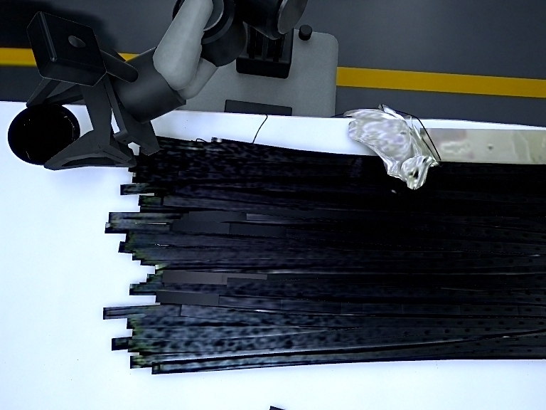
<question>Find the depth of the crumpled sheet at pixel (414, 164). Give it in centimetres. A rough figure will do. Reply in plain English.</question>
<answer>Seen from the camera, the crumpled sheet at pixel (414, 164) lies at a depth of 48 cm.</answer>
<question>From this vantage point, how far off is the surface at (65, 124) (centimetres)? A rough figure will do. Reply in plain English.</question>
<answer>From where the picture was taken, the surface at (65, 124) is about 39 cm away.</answer>
<question>What's the range from the camera to the black straps at pixel (430, 245) (centimetres)? A rough figure will do. Reply in plain English.</question>
<answer>In camera coordinates, the black straps at pixel (430, 245) has a depth of 50 cm.</answer>
